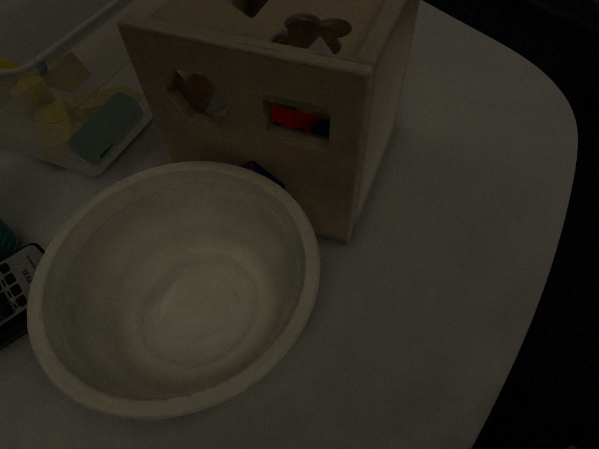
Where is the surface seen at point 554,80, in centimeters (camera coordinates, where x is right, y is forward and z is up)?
(97.3, 159.4, 55.0)

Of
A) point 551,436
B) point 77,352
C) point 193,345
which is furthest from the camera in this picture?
point 551,436

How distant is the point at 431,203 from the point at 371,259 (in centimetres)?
7.1

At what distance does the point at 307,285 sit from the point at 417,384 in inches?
3.70

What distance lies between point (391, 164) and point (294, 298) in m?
0.172

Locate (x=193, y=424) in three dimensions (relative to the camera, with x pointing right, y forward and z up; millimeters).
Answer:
(-60, 236, -113)

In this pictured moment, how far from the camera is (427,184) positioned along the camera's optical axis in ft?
1.095

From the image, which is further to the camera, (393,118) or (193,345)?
(393,118)

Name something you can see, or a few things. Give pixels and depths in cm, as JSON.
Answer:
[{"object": "white bowl", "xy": [109, 314], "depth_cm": 26.1}]

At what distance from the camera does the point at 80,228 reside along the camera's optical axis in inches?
9.68

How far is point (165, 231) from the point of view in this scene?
289 mm

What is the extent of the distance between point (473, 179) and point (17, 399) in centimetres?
34.8

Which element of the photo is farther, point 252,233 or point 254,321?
point 252,233

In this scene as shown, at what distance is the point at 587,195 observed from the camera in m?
1.268

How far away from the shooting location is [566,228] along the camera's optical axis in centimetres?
120.2

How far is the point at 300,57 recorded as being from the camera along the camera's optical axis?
0.643 feet

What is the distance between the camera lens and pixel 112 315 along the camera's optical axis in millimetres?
262

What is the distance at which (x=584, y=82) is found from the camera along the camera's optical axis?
5.194 ft
